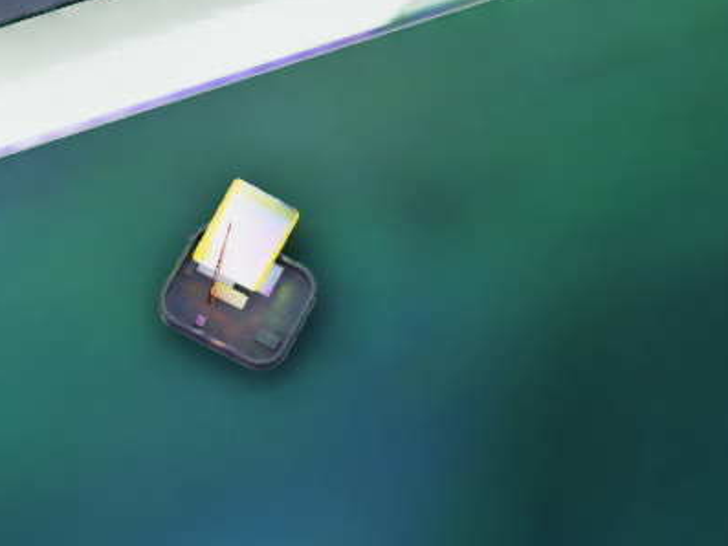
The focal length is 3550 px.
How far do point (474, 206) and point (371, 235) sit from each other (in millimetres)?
39

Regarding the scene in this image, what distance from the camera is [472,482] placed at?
1.286 m

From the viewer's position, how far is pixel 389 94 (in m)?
1.317

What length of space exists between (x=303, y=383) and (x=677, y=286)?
142 mm

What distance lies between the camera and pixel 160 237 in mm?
1303

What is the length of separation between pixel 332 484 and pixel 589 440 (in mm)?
95

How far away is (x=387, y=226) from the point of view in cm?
130.6

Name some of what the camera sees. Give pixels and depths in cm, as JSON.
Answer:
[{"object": "black case", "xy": [224, 259], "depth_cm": 128.4}]

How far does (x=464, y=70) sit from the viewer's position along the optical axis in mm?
1320

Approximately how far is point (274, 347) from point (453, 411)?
70 mm

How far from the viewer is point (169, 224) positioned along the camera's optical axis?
130.4cm

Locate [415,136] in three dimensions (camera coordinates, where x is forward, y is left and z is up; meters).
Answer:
(1.314, -0.019, 0.050)

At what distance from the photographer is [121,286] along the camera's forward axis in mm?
1298

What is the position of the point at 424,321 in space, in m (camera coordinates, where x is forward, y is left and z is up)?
(1.299, -0.022, -0.018)

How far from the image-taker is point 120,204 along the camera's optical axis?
4.282 ft
